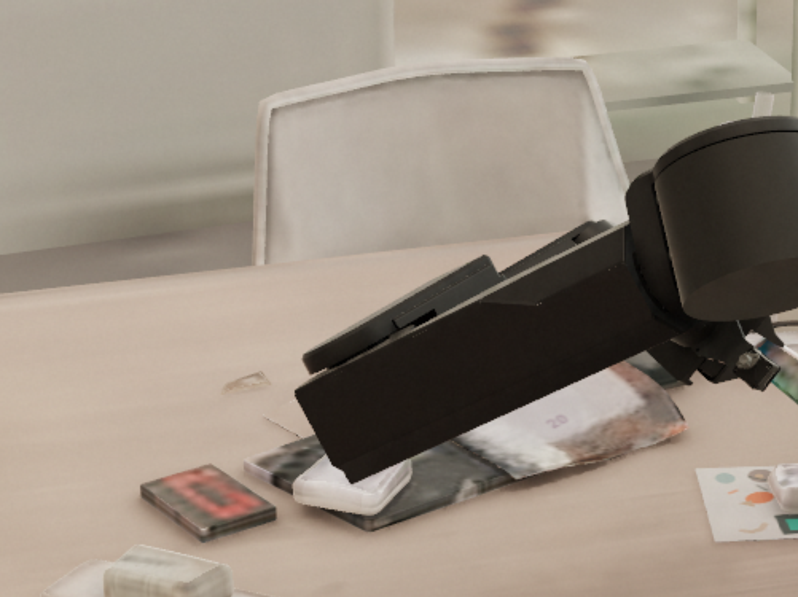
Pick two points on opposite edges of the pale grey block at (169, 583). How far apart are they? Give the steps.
Physical size ≈ 10.7 cm
Edges: (103, 572), (232, 594)
Apparent size = √((232 - 103)² + (594 - 572)²) = 131 px
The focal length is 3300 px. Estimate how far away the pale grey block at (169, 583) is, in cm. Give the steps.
Depth = focal length × physical size / apparent size = 3300 × 10.7 / 131 = 269.5 cm
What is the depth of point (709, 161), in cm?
220.2
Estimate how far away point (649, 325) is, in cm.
226.8
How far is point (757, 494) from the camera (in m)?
2.942
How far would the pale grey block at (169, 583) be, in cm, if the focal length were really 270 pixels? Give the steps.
Depth = focal length × physical size / apparent size = 270 × 10.7 / 131 = 22.1 cm
